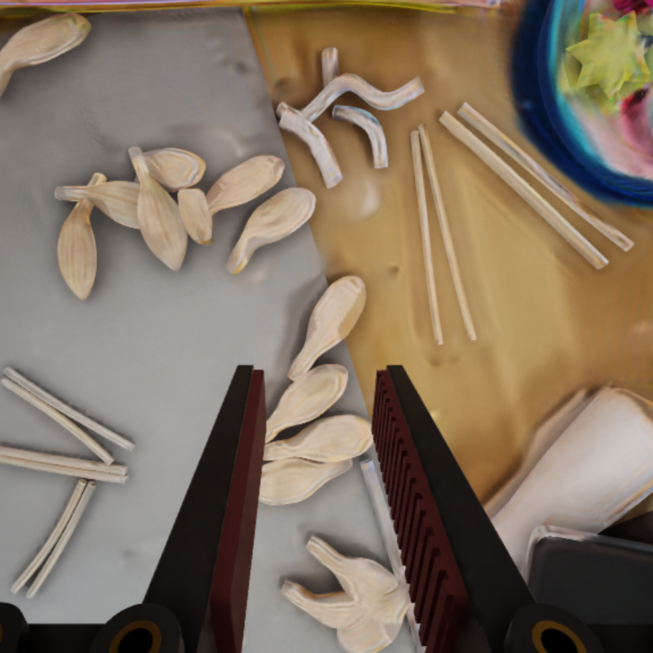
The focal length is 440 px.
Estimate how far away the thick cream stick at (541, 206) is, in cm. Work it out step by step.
Real size: about 13.1 cm
Edge pixels: (442, 115), (605, 265)
Size in the image = sqrt((605 - 442)^2 + (265 - 115)^2) = 222 px
Depth = focal length * real size / size in the image = 440 * 13.1 / 222 = 26.0 cm
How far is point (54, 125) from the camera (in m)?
0.255
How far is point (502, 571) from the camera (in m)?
0.067
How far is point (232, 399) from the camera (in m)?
0.109
